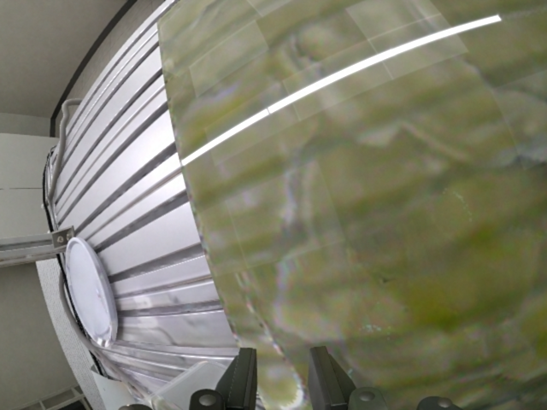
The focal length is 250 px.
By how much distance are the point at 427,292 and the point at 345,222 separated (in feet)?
0.19

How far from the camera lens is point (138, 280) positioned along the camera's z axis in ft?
0.70

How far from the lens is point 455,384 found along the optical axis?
9.7cm

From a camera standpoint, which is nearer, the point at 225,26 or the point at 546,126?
the point at 546,126

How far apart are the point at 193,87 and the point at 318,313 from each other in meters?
0.18

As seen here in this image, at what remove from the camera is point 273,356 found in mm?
150

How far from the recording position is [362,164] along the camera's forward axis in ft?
0.40

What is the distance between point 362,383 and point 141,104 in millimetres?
286

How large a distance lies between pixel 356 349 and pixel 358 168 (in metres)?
0.10

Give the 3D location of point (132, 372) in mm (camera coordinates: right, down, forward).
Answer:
(-188, 225, 249)

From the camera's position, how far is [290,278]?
143 mm

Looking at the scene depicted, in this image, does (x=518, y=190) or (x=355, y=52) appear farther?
(x=355, y=52)

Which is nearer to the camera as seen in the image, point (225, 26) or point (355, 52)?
point (355, 52)

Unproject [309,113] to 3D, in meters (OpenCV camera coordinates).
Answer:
(0.020, -0.051, 0.134)

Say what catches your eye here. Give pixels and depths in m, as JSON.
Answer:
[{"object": "white round plate", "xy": [96, 319], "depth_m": 0.257}]

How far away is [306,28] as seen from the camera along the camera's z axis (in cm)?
13.1

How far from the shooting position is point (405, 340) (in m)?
0.11

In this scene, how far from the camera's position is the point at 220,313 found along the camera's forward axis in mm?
169
